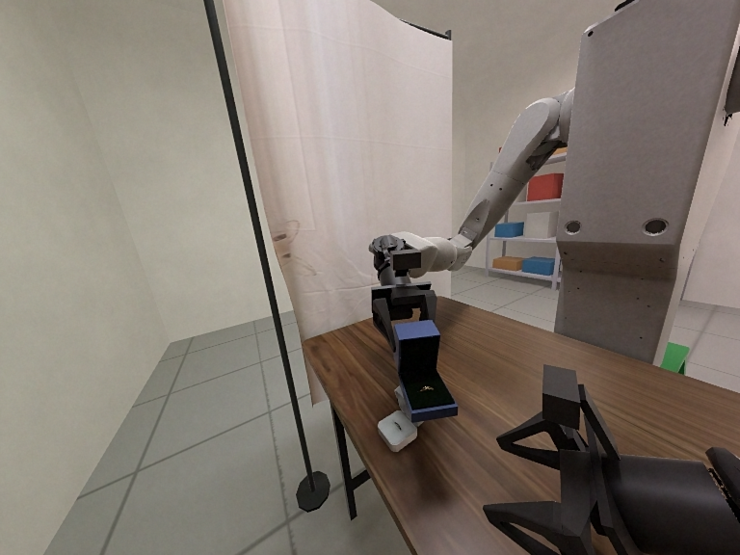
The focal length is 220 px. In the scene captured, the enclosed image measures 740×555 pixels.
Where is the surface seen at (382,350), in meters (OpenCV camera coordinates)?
(0.033, 0.198, 0.608)

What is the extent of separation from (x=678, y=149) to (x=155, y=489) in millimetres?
1973

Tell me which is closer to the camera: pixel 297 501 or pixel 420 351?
pixel 420 351

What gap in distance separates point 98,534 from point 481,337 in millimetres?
1600

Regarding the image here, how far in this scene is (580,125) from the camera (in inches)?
18.57

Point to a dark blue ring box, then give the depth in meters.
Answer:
(436, 406), 0.268 meters

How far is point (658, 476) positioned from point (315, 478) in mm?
1178

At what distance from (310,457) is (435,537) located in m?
1.061

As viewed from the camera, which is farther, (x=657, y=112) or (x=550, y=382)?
(x=657, y=112)

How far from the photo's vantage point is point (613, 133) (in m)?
0.435

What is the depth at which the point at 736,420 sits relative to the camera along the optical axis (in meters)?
0.344

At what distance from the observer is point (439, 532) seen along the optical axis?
253 millimetres

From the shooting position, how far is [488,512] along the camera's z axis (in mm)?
207

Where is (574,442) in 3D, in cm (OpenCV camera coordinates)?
(20.7, 16.7, 22.6)

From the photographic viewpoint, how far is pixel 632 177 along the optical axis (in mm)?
426

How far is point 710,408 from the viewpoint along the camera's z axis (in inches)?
14.45

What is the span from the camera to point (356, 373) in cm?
52.6

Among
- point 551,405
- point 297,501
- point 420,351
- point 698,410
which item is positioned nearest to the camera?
point 551,405
